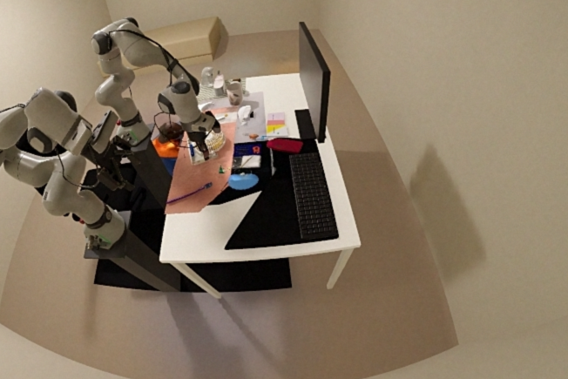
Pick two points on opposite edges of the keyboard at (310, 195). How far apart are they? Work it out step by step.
Real size ≈ 12.8 cm
Edge pixels: (295, 198), (327, 193)
Size in pixels = √((327 - 295)² + (198 - 193)²) = 32 px
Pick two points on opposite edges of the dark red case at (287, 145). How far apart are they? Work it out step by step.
Real size ≈ 16.3 cm
Edge pixels: (267, 142), (301, 147)
Size in pixels = √((301 - 267)² + (147 - 142)²) = 34 px
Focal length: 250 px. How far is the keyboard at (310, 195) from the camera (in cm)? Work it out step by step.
Depth = focal length × real size / size in pixels = 250 × 12.8 / 32 = 100.0 cm
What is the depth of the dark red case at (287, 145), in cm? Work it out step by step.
Depth = focal length × real size / size in pixels = 250 × 16.3 / 34 = 119.9 cm
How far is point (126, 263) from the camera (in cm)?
97.9
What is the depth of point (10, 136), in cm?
41.4
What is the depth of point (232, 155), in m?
1.175
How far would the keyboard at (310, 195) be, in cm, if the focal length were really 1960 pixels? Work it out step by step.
Depth = focal length × real size / size in pixels = 1960 × 12.8 / 32 = 784.0 cm
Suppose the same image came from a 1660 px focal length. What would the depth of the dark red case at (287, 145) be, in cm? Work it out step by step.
Depth = focal length × real size / size in pixels = 1660 × 16.3 / 34 = 795.8 cm
